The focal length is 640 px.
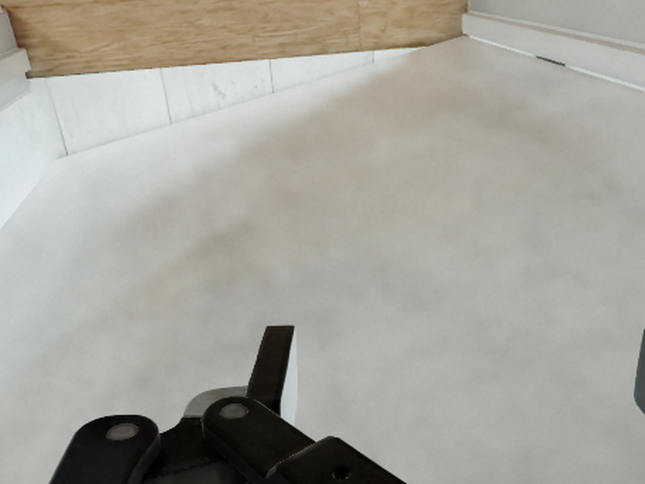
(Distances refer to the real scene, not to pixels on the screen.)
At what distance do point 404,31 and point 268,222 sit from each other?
0.719 m

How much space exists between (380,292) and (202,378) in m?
0.144

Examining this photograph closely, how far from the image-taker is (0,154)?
4.004 feet

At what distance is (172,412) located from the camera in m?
0.416

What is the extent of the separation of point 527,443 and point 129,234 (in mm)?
555

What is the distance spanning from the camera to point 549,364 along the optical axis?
1.165ft

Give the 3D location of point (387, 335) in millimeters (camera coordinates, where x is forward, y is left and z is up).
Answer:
(426, -45, -64)

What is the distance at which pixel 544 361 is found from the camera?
1.176 ft

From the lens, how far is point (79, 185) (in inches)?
39.64

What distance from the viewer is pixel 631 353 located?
344 mm

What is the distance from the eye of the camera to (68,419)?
443 mm

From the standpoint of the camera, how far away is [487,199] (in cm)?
56.9

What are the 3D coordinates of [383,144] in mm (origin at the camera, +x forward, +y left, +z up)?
(787, -76, 117)

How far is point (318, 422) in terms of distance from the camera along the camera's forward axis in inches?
14.46

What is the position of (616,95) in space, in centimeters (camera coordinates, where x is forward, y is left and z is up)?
(71.7, -33.4, 16.4)
